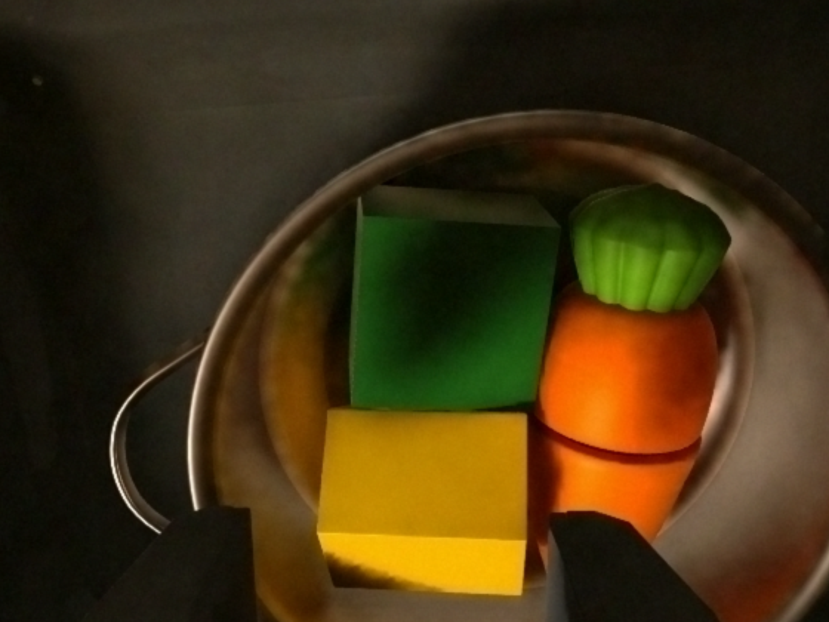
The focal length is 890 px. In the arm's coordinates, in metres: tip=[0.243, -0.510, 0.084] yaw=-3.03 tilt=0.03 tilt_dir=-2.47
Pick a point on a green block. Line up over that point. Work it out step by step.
Green block: at (427, 259)
Where the gripper would land: (399, 475)
Error right in the picture ≈ 0.005 m
Error up in the picture ≈ 0.042 m
Picture right, in the arm's axes = (cos(yaw), sin(yaw)) = (cos(-3.03), sin(-3.03)) = (-0.994, -0.111)
Picture up, in the arm's axes = (-sin(yaw), cos(yaw)) = (0.111, -0.994)
Move = error right × picture right + error up × picture up = 0.005 × (-0.994, -0.111) + 0.042 × (0.111, -0.994) = (0.000, -0.042) m
Goal = tip + move = (0.243, -0.510) + (0.000, -0.042) = (0.243, -0.552) m
Length of the move = √(0.000² + (-0.042)²) = 0.042 m
Lined up before moving (within 0.02 m)? 0.042 ≥ 0.02, so no
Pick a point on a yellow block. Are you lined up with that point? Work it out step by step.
Yellow block: at (467, 511)
Where the gripper would land: (399, 475)
Error right in the picture ≈ 0.013 m
Error up in the picture ≈ -0.004 m
Picture right, in the arm's axes = (cos(yaw), sin(yaw)) = (cos(-3.03), sin(-3.03)) = (-0.994, -0.111)
Picture up, in the arm's axes = (-sin(yaw), cos(yaw)) = (0.111, -0.994)
Move = error right × picture right + error up × picture up = 0.013 × (-0.994, -0.111) + (-0.004) × (0.111, -0.994) = (-0.013, 0.003) m
Goal = tip + move = (0.243, -0.510) + (-0.013, 0.003) = (0.230, -0.507) m
Length of the move = √((-0.013)² + 0.003²) = 0.013 m
Lined up (within 0.02 m)? 0.013 < 0.02, so yes
